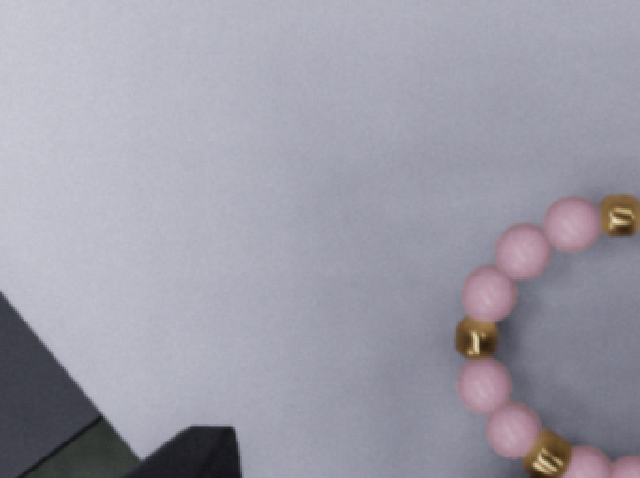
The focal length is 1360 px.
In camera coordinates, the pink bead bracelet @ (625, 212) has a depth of 3.9 inches.
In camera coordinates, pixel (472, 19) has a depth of 4.0 inches.
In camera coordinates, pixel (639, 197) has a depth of 4.0 inches.
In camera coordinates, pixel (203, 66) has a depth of 4.1 inches.
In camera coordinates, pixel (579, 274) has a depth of 4.1 inches.
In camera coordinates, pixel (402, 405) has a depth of 4.3 inches.
